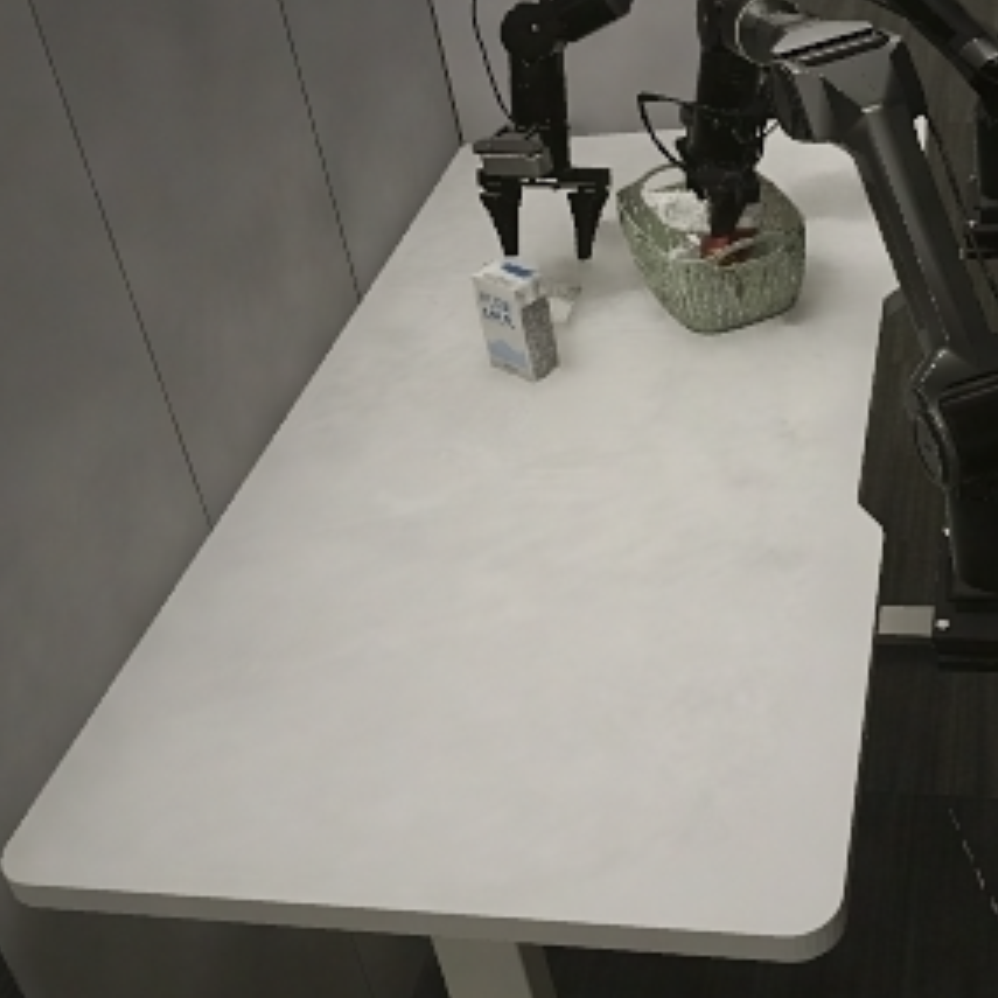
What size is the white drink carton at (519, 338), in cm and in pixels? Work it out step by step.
Actual size ≈ 11.8 cm
Edge pixels: (504, 262), (528, 381)
Apparent size = √((528 - 504)² + (381 - 262)²) = 121 px
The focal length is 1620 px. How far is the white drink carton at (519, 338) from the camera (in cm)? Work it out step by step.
Depth = focal length × actual size / apparent size = 1620 × 11.8 / 121 = 158.0 cm
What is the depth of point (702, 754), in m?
1.128
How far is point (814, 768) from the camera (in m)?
1.100
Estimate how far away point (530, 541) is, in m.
1.368
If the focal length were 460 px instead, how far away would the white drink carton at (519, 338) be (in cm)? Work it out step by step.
Depth = focal length × actual size / apparent size = 460 × 11.8 / 121 = 44.9 cm
